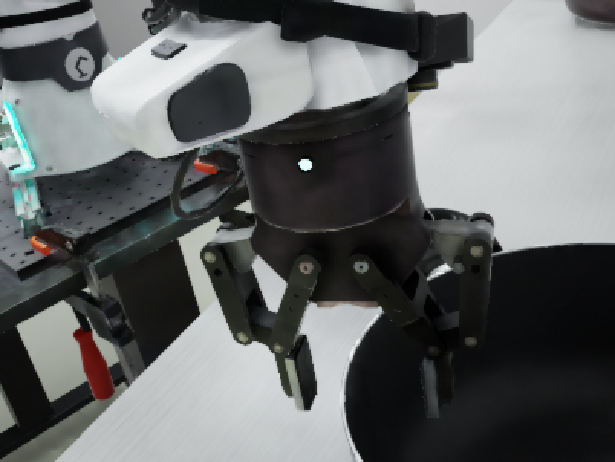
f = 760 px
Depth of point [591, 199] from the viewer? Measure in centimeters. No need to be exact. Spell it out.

seventy-two centimetres

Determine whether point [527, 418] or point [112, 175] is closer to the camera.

point [527, 418]

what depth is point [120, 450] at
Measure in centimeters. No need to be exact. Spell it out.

fifty-one centimetres

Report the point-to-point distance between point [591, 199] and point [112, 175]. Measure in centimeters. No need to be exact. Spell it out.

fifty-three centimetres

